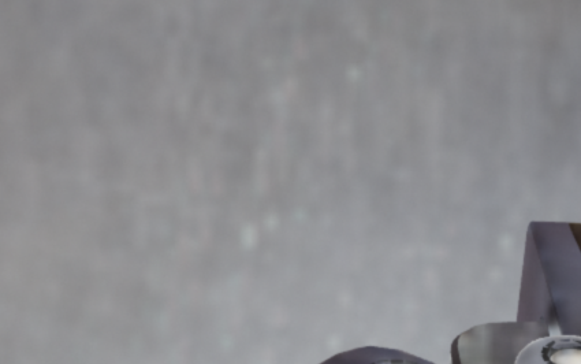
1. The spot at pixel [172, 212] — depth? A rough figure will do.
Estimated at 29 centimetres.
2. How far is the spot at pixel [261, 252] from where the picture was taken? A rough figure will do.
It's about 29 centimetres away.
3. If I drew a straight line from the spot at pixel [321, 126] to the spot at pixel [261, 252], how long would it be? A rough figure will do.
Around 3 centimetres, point to point.
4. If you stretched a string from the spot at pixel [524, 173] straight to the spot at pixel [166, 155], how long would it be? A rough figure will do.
My estimate is 8 centimetres.
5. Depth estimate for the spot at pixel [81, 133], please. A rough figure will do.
28 centimetres or so.
